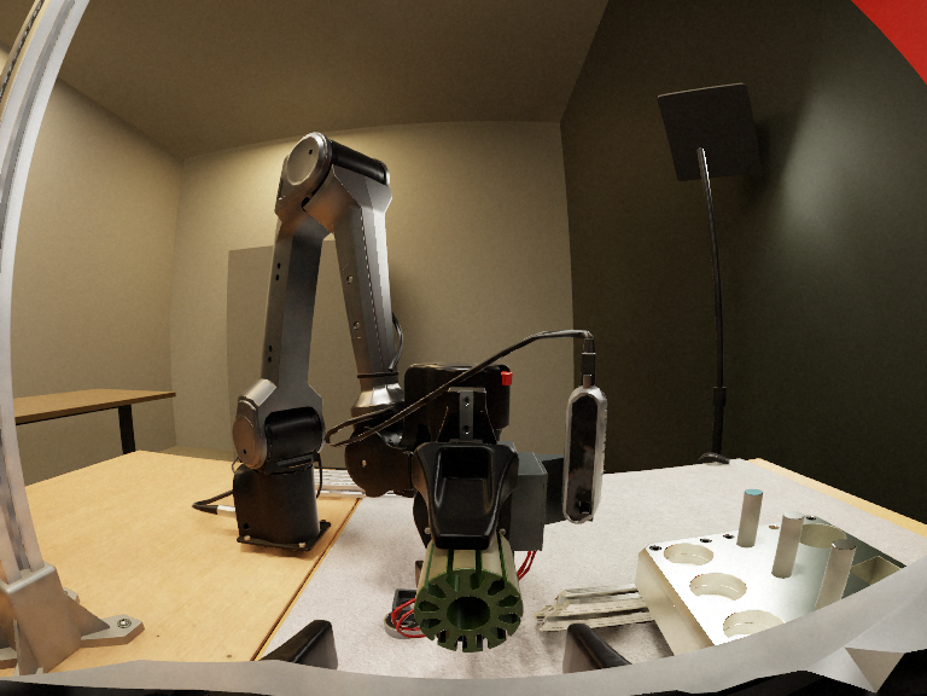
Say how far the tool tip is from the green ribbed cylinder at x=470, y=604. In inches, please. 1.7 in from the fingertips.
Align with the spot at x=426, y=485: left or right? That's left.
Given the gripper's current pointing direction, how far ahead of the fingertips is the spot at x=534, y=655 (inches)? Estimated 5.5 in.
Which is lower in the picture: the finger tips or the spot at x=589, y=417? In the picture, the finger tips appear lower than the spot at x=589, y=417.
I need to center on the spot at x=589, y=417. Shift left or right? Right for the spot at x=589, y=417.
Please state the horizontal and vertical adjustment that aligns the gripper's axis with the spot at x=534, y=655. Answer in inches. Go 2.2 in right and 4.9 in down.
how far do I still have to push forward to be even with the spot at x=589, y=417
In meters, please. Close to 0.133 m.
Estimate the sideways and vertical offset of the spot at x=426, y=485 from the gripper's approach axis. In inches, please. It's 0.5 in left and 1.3 in up.
